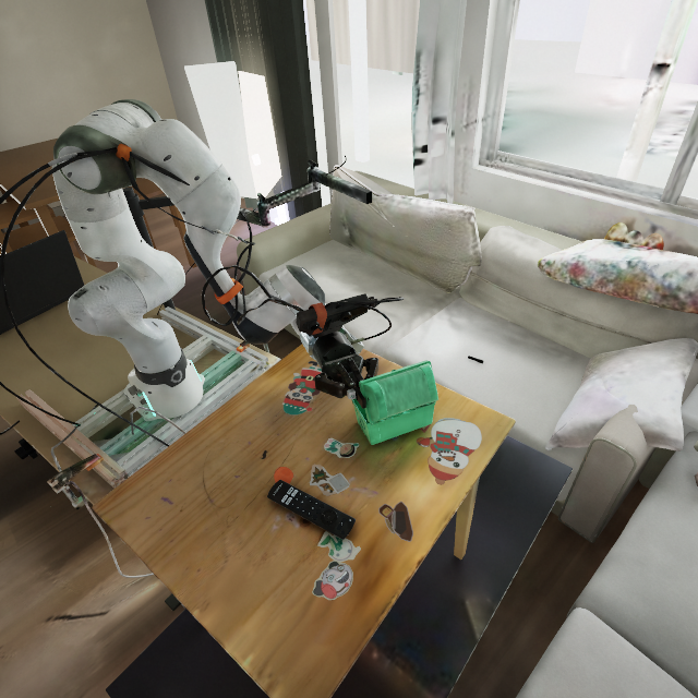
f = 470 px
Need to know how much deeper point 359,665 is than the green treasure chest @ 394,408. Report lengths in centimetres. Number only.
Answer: 26.4
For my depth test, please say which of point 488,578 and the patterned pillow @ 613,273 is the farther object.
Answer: patterned pillow @ 613,273
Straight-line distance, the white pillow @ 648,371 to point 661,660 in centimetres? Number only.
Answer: 86.7
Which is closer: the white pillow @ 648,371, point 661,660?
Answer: point 661,660
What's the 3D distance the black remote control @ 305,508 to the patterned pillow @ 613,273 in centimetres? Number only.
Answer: 154.8
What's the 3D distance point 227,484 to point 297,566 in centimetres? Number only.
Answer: 20.1
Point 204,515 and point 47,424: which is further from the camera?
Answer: point 47,424
